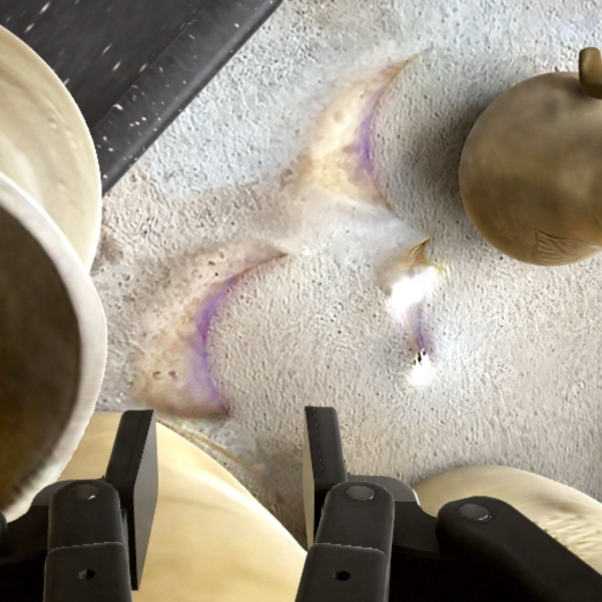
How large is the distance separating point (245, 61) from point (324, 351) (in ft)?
0.903

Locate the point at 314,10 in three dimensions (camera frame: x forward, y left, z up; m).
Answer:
(0.754, -0.011, 0.240)

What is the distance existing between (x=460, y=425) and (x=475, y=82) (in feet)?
1.111

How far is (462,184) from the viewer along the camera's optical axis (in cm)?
78.7

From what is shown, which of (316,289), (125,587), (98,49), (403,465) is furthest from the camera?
(403,465)

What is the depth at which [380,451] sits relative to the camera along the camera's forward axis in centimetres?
90.9

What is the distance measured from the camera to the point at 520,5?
808mm

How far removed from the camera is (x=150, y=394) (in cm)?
81.6

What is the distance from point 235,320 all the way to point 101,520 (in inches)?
26.48

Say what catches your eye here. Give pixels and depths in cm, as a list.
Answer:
- tan pot (532, 185): 73.0 cm

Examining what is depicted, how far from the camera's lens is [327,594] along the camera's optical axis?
12.4cm

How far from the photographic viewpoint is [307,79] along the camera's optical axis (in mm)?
770

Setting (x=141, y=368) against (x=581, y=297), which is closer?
(x=141, y=368)

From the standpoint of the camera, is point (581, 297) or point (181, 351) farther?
point (581, 297)

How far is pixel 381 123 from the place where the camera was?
0.803 m

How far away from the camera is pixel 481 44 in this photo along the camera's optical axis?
808 millimetres

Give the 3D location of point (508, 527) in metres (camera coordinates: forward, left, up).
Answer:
(0.148, -0.033, -0.036)

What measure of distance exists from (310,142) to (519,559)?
0.673 m
